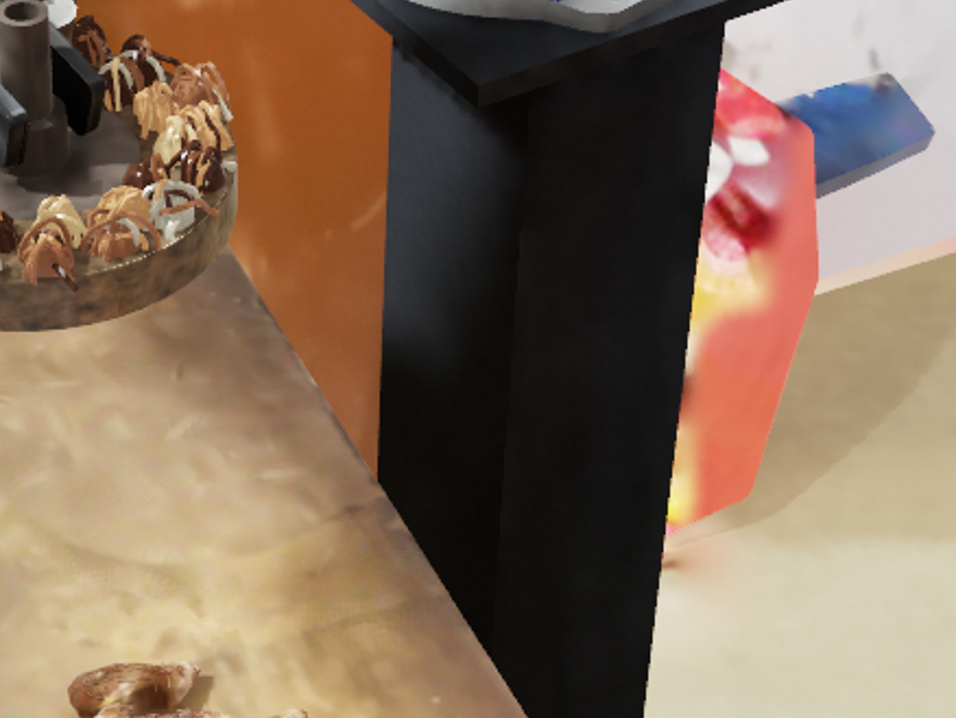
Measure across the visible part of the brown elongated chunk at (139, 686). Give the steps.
True span ≈ 4.2 cm
Edge pixels: (67, 695), (196, 680)
Span in the image = √((196 − 67)² + (695 − 680)²) = 130 px
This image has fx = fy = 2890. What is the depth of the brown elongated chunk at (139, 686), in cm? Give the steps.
Distance from the camera = focal length × true span ÷ span in the image = 2890 × 4.2 ÷ 130 = 93.4 cm
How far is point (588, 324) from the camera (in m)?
1.432
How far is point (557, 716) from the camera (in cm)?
160.7
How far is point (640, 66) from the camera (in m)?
1.349
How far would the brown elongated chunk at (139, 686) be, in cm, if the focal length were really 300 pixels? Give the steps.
Distance from the camera = focal length × true span ÷ span in the image = 300 × 4.2 ÷ 130 = 9.7 cm
